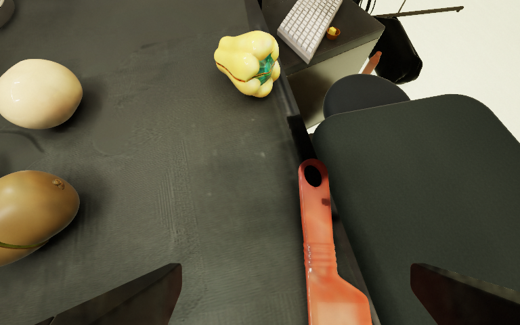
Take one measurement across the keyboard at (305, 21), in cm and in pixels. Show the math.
Actual span ≈ 14.1 cm
Endpoints: (289, 12), (325, 32)
Apparent span = √((325 - 289)² + (32 - 12)²) = 41 px
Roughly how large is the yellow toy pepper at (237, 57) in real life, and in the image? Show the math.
Actual span ≈ 5.8 cm
Endpoints: (216, 62), (278, 50)
Apparent span = √((278 - 216)² + (62 - 50)²) = 63 px
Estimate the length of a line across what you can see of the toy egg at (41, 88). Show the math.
Actual span ≈ 5.5 cm
Endpoints: (41, 59), (41, 129)
Apparent span = 129 - 59 = 70 px
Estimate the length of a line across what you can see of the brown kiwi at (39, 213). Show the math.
Actual span ≈ 4.4 cm
Endpoints: (39, 171), (39, 243)
Apparent span = 243 - 171 = 72 px
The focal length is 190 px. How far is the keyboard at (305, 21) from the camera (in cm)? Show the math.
Depth = focal length · actual span / apparent span = 190 · 14.1 / 41 = 65.3 cm
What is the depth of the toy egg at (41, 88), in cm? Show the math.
Depth = focal length · actual span / apparent span = 190 · 5.5 / 70 = 14.9 cm
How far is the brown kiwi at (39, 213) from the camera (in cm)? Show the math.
Depth = focal length · actual span / apparent span = 190 · 4.4 / 72 = 11.6 cm
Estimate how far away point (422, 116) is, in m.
0.48
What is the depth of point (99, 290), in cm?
12.4
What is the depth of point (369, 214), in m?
0.38
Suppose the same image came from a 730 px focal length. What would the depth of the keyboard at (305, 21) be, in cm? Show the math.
Depth = focal length · actual span / apparent span = 730 · 14.1 / 41 = 251.0 cm
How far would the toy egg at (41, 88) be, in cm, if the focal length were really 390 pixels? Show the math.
Depth = focal length · actual span / apparent span = 390 · 5.5 / 70 = 30.6 cm
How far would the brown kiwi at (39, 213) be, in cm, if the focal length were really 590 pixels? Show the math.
Depth = focal length · actual span / apparent span = 590 · 4.4 / 72 = 36.1 cm
